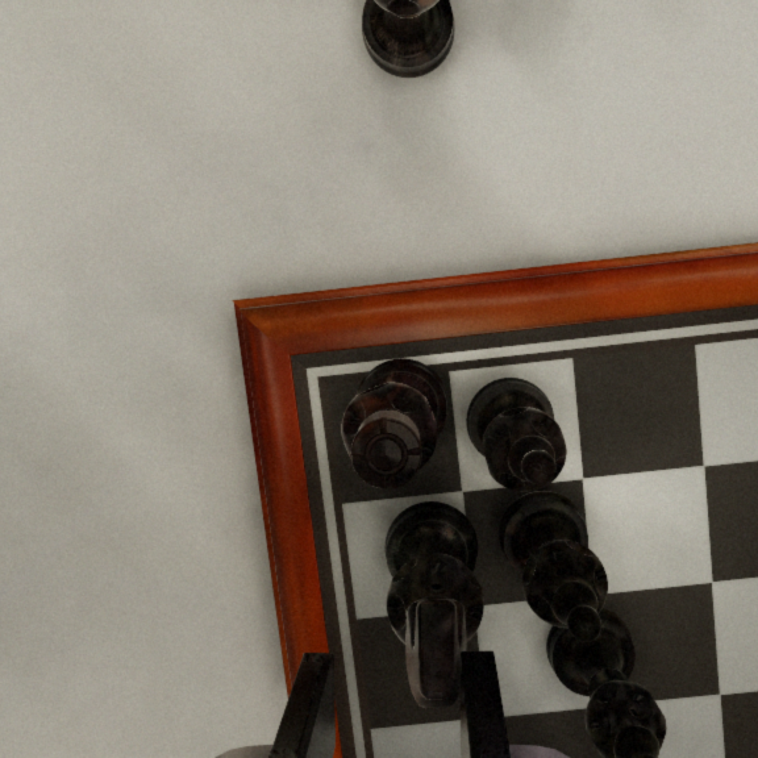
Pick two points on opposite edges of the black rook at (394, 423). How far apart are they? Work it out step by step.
Physical size ≈ 2.4 cm
Edge pixels: (350, 401), (436, 444)
Size in the image = √((436 − 350)² + (444 − 401)²) = 96 px
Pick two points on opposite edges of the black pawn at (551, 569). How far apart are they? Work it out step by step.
Physical size ≈ 2.1 cm
Edge pixels: (522, 582), (594, 553)
Size in the image = √((594 − 522)² + (582 − 553)²) = 78 px
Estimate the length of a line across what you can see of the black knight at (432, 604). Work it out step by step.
Physical size ≈ 2.5 cm
Edge pixels: (386, 606), (484, 602)
Size in the image = √((484 − 386)² + (606 − 602)²) = 98 px
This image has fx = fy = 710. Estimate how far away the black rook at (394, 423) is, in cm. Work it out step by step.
Depth = focal length × physical size / size in the image = 710 × 2.4 / 96 = 17.8 cm
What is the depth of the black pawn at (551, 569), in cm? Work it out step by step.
Depth = focal length × physical size / size in the image = 710 × 2.1 / 78 = 19.1 cm
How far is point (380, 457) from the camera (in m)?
0.149
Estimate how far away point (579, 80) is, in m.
0.233
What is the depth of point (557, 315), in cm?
22.3
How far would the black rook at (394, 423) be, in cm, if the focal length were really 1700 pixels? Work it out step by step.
Depth = focal length × physical size / size in the image = 1700 × 2.4 / 96 = 42.5 cm
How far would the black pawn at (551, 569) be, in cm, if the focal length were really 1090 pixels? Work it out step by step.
Depth = focal length × physical size / size in the image = 1090 × 2.1 / 78 = 29.3 cm
